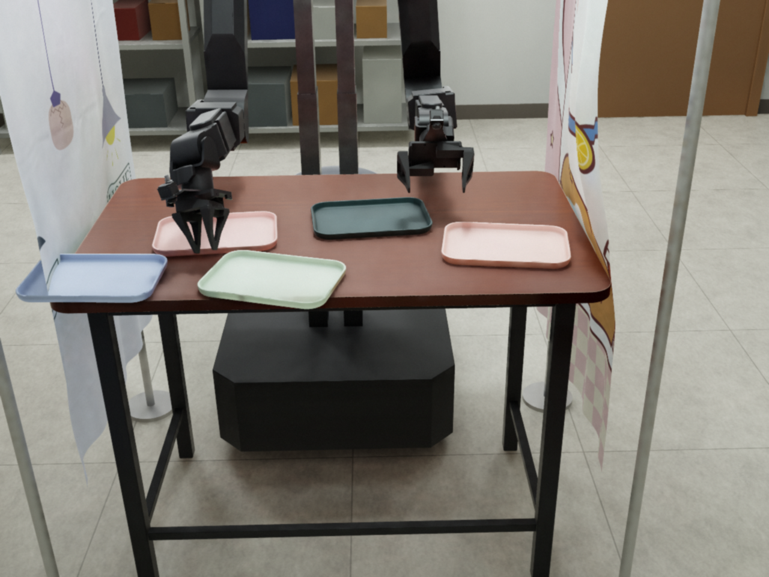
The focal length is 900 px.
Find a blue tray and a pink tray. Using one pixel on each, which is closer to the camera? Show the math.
Blue tray: at (131, 287), depth ≈ 157.3 cm
Pink tray: at (519, 238), depth ≈ 173.2 cm
Compare the depths: 157.3 < 173.2
Answer: blue tray
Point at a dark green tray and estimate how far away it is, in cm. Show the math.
Pixel: (336, 228)
Edge pixels: (312, 221), (429, 214)
Apparent size = √((429 − 312)² + (221 − 214)²) = 117 px
Actual size ≈ 23.8 cm
Depth = focal length × actual size ÷ apparent size = 900 × 23.8 ÷ 117 = 183.1 cm
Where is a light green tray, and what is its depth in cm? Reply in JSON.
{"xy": [291, 276], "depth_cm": 160.2}
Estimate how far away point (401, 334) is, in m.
2.376
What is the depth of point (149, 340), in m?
2.857
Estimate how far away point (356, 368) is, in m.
2.230
